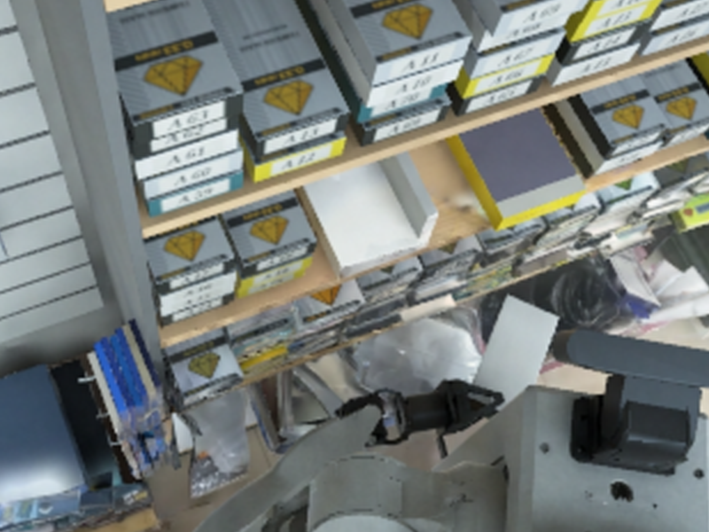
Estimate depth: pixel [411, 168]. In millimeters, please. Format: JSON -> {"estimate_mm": 1175}
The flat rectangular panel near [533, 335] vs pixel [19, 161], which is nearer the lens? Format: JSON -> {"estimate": "pixel [19, 161]"}
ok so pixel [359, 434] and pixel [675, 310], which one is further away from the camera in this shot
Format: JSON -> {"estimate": "pixel [675, 310]"}
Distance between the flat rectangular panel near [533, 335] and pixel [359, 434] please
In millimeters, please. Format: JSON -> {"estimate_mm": 344}
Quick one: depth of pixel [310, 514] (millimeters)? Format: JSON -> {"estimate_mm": 886}
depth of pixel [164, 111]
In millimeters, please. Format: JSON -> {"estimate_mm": 712}
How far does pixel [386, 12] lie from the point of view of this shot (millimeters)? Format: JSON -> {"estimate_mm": 824}
